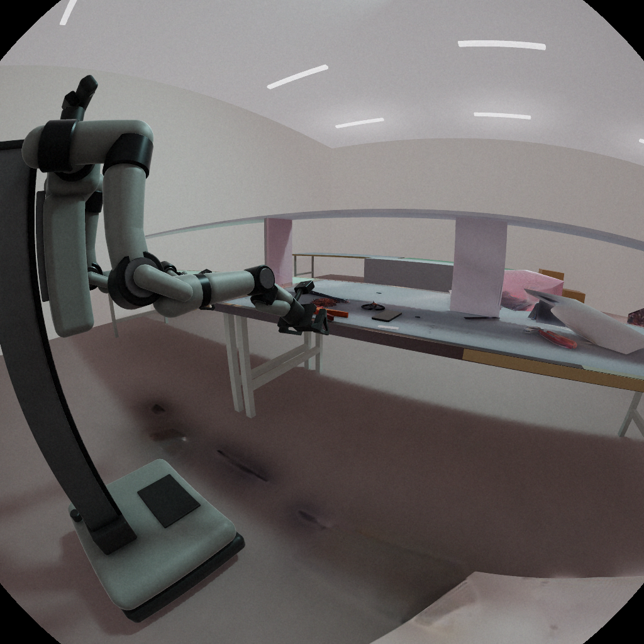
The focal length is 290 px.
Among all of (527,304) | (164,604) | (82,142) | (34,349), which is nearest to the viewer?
(82,142)

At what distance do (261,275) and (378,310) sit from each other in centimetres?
67.9

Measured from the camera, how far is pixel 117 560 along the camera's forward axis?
0.445 meters

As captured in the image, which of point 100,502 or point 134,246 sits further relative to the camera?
point 100,502

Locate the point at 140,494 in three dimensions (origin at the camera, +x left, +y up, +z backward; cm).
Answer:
(61.0, -58.1, -70.2)

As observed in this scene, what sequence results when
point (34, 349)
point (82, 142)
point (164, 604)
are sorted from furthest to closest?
point (164, 604), point (34, 349), point (82, 142)

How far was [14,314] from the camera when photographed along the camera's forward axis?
1.043 ft

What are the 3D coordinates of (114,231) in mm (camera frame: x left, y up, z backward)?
(316, 138, -339)

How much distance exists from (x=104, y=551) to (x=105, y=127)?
0.998 m

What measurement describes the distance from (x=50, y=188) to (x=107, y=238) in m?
0.211

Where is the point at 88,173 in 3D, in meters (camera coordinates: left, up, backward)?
(0.446, 0.285, -0.365)

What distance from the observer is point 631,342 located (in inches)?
25.63

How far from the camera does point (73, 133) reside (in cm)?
26.2

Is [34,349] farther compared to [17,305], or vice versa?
[34,349]

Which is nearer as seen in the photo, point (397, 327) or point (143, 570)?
point (143, 570)

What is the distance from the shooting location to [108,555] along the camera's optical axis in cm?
44.7

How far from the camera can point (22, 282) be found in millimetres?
327

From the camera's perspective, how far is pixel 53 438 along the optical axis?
39.3cm

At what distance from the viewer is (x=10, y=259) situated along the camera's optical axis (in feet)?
0.968

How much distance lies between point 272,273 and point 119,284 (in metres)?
0.341

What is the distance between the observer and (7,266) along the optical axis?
0.293m

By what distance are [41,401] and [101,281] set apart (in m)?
0.406

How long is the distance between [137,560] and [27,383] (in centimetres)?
55.2
